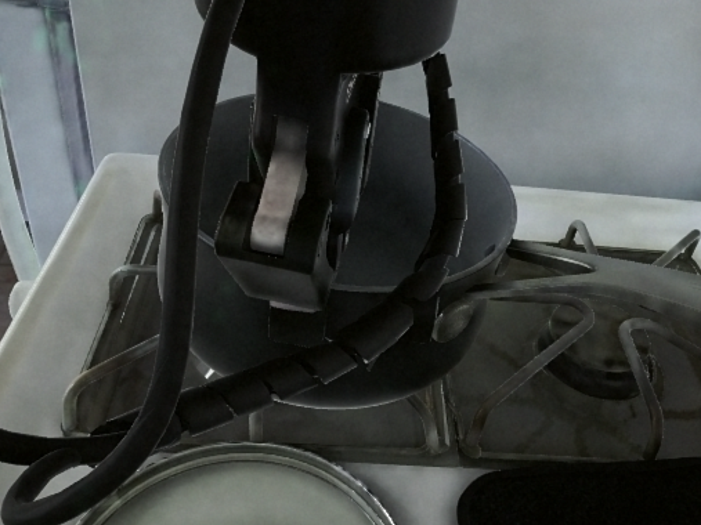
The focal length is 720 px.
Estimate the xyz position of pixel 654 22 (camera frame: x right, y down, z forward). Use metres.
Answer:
(0.246, -0.194, 0.575)

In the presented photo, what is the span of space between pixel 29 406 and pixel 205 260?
0.19m

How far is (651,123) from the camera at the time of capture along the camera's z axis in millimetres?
630

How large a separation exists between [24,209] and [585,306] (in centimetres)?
186.0

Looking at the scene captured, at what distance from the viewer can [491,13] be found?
57.2cm

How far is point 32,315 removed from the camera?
45.6 centimetres

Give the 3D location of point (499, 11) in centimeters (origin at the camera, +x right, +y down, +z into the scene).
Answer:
(11.9, -20.0, 57.1)

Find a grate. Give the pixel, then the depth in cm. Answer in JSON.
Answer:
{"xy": [69, 398], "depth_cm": 38.8}

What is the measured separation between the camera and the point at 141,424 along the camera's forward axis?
4.24 inches

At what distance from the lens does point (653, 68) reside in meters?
0.60

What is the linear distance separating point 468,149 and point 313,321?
0.504ft

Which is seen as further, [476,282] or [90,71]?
[90,71]

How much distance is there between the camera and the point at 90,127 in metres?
0.64

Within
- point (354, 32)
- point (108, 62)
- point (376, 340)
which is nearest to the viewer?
point (354, 32)

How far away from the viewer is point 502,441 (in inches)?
17.62

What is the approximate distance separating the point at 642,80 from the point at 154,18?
407 mm

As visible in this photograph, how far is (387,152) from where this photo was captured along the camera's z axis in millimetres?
414

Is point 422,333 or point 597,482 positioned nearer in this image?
point 422,333
